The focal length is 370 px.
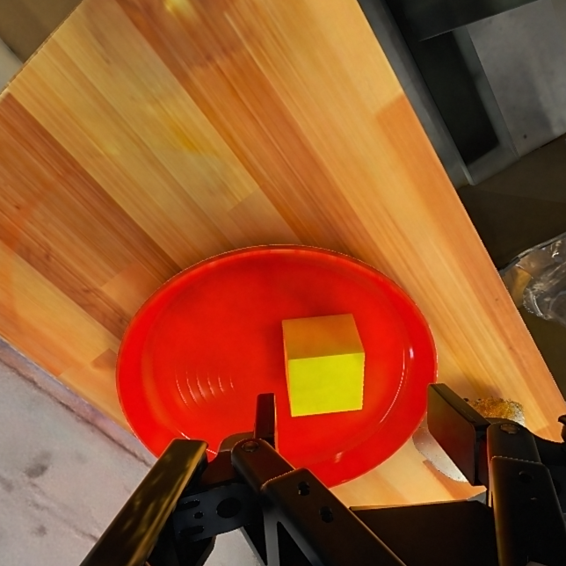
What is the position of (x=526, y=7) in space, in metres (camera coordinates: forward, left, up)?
(0.642, -0.406, 0.458)

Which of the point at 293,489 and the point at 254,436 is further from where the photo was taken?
the point at 254,436

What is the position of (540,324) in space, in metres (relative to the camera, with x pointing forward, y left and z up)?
(0.830, -0.573, -0.094)

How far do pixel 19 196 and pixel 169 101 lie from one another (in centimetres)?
8.7

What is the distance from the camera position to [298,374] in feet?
0.637

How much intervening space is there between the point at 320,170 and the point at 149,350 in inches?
5.42

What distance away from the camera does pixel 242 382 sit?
22.8 centimetres

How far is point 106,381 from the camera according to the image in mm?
230

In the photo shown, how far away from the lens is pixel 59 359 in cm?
22.1

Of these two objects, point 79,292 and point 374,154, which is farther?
point 79,292

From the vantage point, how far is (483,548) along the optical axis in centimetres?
7.2

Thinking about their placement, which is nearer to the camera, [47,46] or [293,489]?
[293,489]

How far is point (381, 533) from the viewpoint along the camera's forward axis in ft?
0.253

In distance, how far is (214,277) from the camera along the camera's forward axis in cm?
19.8

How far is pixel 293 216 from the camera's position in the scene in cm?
19.0

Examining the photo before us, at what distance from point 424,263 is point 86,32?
18.7 cm
